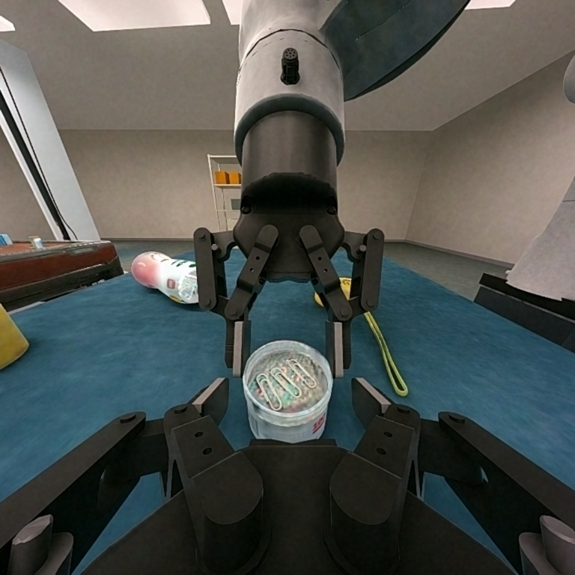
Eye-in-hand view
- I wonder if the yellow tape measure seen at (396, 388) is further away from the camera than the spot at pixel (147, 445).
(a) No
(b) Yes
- (b) Yes
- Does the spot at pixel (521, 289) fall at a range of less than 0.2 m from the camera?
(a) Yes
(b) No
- (b) No
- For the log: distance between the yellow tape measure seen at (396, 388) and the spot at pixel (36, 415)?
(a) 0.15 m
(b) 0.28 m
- (b) 0.28 m
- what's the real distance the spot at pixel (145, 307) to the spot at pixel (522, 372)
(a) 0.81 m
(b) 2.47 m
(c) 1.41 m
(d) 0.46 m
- (d) 0.46 m
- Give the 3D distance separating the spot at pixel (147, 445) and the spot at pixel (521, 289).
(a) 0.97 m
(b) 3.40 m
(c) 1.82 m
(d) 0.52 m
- (d) 0.52 m
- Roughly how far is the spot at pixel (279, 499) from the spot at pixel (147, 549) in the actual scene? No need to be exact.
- 0.03 m
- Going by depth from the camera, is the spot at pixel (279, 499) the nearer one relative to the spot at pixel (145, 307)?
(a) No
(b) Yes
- (b) Yes
